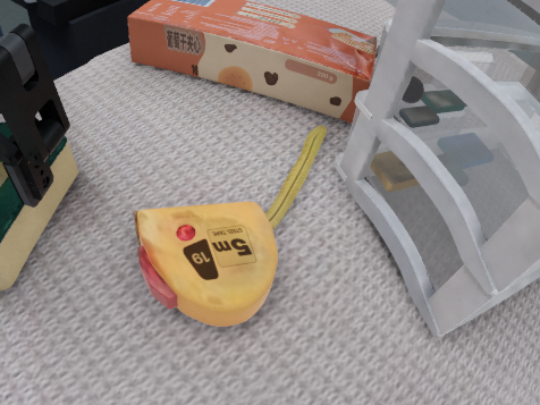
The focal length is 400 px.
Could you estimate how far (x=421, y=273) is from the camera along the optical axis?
240 mm

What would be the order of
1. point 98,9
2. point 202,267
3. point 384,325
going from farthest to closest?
point 98,9 → point 384,325 → point 202,267

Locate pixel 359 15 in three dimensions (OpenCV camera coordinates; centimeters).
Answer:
(12.7, -25.4, 50.0)

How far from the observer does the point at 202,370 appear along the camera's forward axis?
0.656ft

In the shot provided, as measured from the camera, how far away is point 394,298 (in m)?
0.25

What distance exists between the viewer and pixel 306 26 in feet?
1.14

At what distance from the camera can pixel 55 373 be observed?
18.1cm

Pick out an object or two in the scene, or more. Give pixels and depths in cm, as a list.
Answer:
- orange cardboard food box (242, 33): 31.9 cm
- yellow tape measure (213, 260): 20.7 cm

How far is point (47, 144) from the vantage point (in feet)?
0.51

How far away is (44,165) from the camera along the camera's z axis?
183 millimetres

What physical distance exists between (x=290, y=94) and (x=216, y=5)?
0.12 metres

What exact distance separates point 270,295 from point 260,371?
0.154 feet

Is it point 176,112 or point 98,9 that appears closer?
point 176,112

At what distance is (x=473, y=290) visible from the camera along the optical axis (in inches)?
7.74

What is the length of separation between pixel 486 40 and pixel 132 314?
0.936ft

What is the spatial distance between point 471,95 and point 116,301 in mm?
218

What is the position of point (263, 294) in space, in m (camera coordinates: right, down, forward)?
(-0.003, 0.048, 0.204)

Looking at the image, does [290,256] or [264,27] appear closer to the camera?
[290,256]
